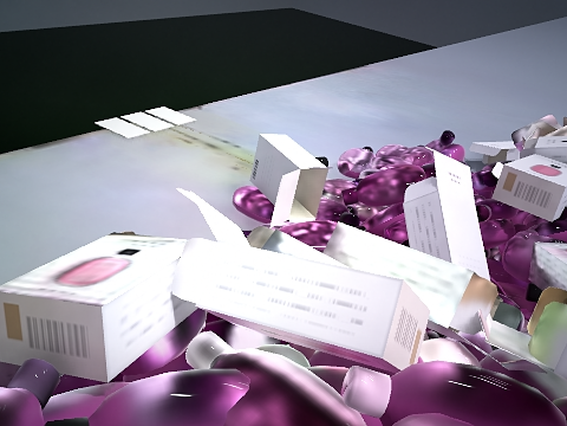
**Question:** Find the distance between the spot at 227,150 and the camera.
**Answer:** It's about 0.735 m away.

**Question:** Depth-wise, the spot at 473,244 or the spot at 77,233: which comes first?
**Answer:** The nearer one is the spot at 473,244.

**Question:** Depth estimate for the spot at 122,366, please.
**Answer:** The depth is 0.231 m.

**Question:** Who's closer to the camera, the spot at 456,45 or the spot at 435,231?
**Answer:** That would be the spot at 435,231.

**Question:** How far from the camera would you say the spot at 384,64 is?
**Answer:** Somewhere near 1.263 m.

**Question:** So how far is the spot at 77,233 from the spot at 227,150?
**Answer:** Around 0.251 m.

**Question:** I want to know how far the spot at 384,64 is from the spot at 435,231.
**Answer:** Approximately 0.894 m.

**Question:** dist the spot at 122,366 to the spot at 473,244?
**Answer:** The distance is about 0.280 m.

